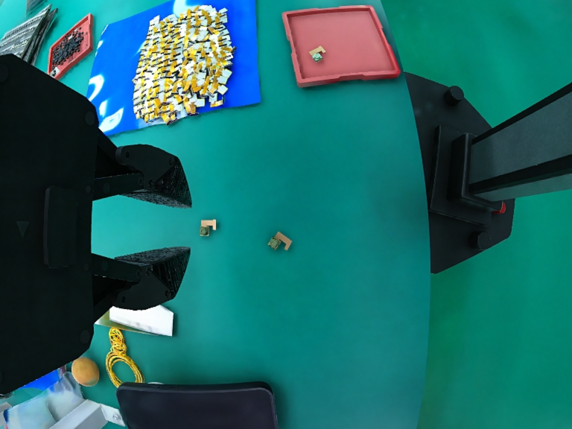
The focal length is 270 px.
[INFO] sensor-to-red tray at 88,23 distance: 0.255 m.
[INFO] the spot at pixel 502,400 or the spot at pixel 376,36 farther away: The spot at pixel 502,400.
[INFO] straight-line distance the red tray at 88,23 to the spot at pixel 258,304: 0.473 m.
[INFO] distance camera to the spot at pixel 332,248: 0.224 m.
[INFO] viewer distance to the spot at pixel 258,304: 0.227 m.
